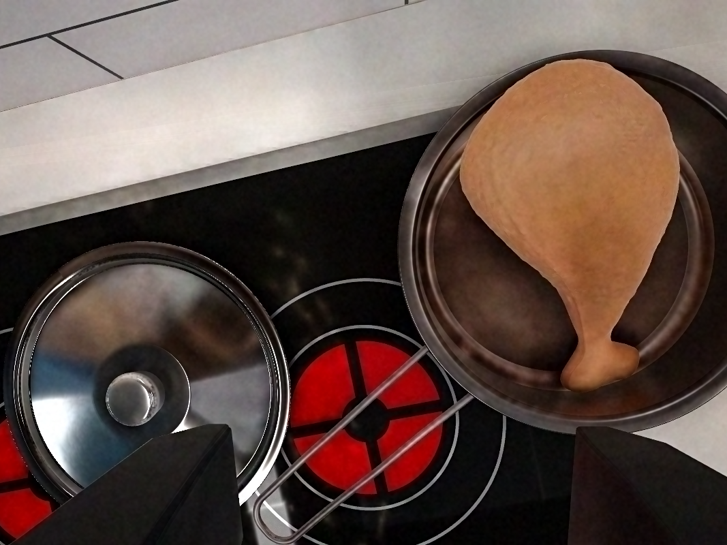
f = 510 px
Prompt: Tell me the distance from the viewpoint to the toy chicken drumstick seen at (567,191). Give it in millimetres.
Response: 107 millimetres

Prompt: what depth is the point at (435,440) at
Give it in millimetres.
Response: 164 millimetres

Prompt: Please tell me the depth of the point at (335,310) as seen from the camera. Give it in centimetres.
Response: 16.6 centimetres

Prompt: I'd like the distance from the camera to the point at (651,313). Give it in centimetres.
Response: 15.5 centimetres

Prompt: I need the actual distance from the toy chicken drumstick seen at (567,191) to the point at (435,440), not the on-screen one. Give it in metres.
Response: 0.094 metres

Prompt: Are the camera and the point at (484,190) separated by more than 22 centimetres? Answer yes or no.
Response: no

